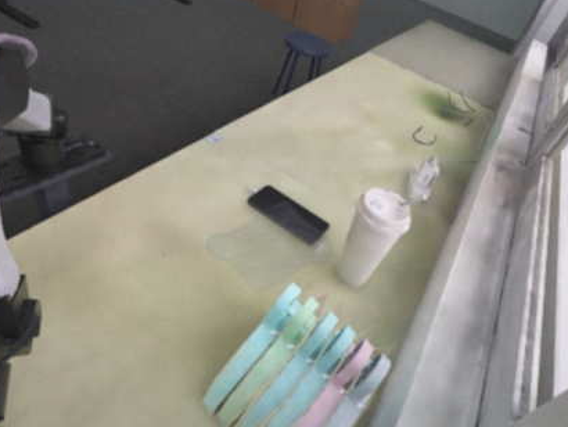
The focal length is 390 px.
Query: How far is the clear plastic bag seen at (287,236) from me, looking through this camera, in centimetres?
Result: 75.5
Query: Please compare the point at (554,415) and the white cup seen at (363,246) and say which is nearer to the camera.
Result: point at (554,415)
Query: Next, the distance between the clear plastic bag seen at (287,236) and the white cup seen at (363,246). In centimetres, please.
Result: 17.5
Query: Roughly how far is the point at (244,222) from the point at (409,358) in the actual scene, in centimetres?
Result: 38.7
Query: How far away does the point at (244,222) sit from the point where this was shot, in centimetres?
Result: 77.4
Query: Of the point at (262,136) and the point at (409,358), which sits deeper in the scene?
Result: point at (262,136)
